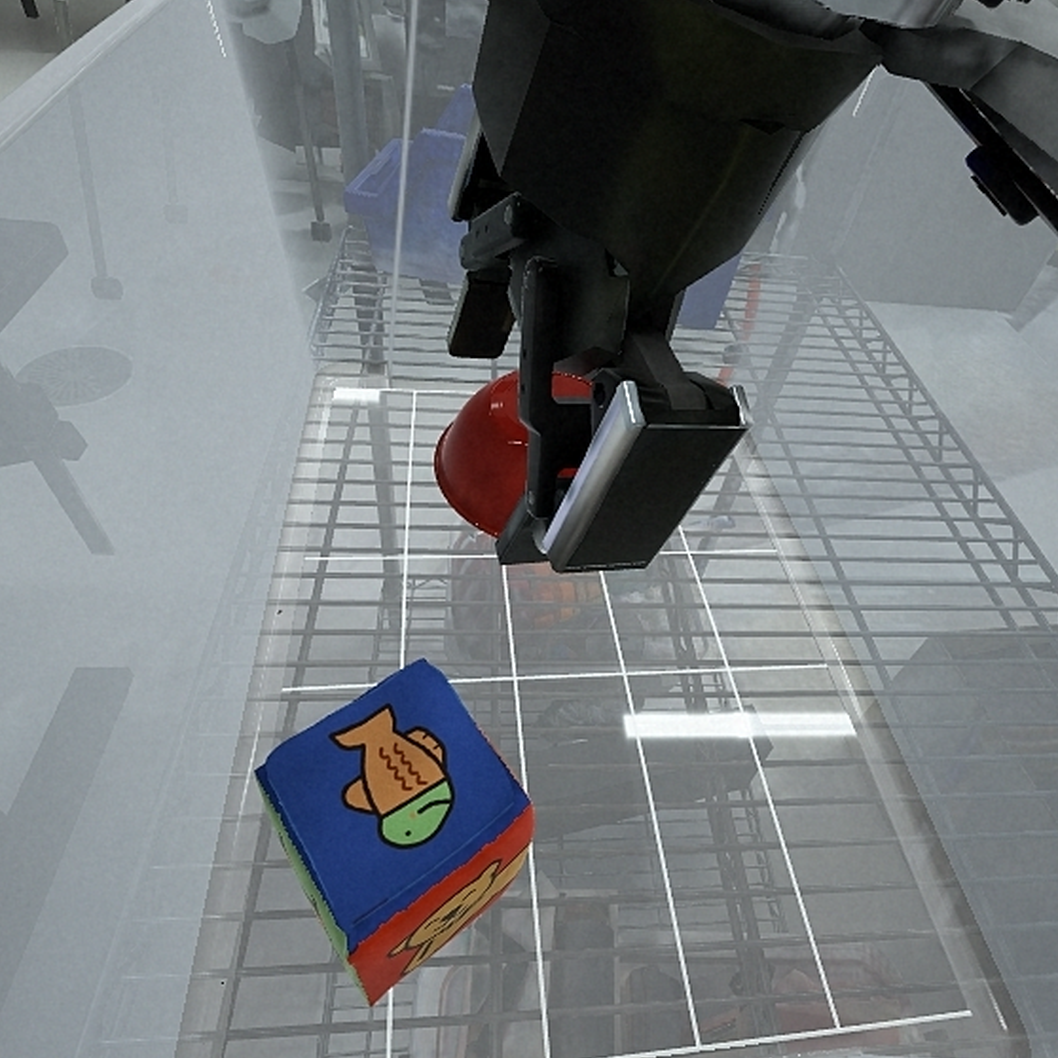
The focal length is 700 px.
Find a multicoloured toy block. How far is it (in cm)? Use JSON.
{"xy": [435, 804], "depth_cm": 23.9}
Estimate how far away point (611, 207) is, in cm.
14.1
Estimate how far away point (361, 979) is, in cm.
23.5
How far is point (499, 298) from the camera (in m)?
0.256
